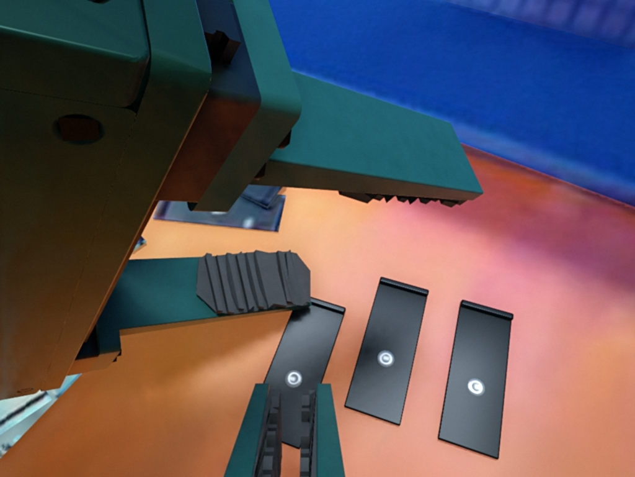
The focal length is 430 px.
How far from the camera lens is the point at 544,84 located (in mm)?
238

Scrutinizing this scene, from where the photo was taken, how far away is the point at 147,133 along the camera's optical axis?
0.04m

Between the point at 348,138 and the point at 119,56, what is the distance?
60 millimetres

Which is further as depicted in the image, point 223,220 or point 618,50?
point 618,50

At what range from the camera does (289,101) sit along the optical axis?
53mm

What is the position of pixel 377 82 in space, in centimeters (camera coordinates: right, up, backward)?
(3.3, 8.6, -23.9)

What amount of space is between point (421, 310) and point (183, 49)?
164 millimetres

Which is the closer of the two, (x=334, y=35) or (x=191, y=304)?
(x=191, y=304)

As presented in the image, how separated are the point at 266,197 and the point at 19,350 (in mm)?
133

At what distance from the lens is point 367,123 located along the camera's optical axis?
0.10 metres

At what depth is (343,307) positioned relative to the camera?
0.18 m

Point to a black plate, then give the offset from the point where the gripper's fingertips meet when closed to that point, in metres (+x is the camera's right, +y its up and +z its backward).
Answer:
(386, 348), offset (0.035, 0.008, -0.052)

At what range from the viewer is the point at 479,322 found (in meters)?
0.18

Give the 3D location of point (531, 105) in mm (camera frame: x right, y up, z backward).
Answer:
(111, 69, -224)

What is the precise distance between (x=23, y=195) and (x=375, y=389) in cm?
14.7

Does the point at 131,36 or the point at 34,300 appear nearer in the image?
the point at 131,36

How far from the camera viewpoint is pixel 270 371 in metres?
0.17

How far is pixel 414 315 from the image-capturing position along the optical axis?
0.607 ft
